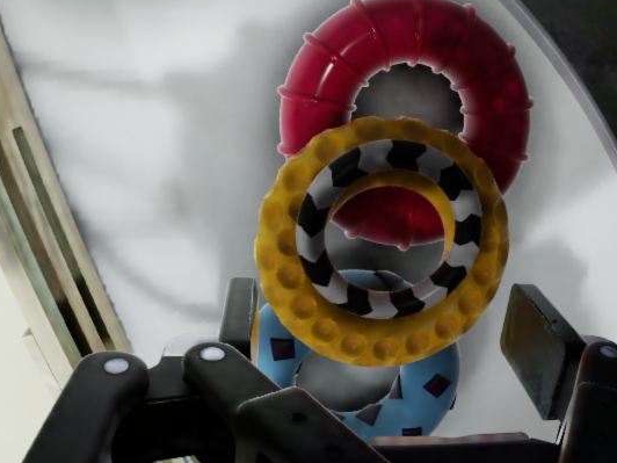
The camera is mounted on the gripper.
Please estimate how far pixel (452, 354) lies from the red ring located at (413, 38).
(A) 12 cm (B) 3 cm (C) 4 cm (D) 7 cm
(A) 12 cm
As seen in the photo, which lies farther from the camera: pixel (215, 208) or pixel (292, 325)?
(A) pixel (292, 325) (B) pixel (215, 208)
(B) pixel (215, 208)
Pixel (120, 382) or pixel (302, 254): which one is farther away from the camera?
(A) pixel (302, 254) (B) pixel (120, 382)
(A) pixel (302, 254)
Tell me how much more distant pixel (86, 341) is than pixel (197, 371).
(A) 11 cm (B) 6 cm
(A) 11 cm
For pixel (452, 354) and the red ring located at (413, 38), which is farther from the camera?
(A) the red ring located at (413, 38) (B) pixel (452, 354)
(B) pixel (452, 354)
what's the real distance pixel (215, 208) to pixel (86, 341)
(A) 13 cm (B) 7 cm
(B) 7 cm
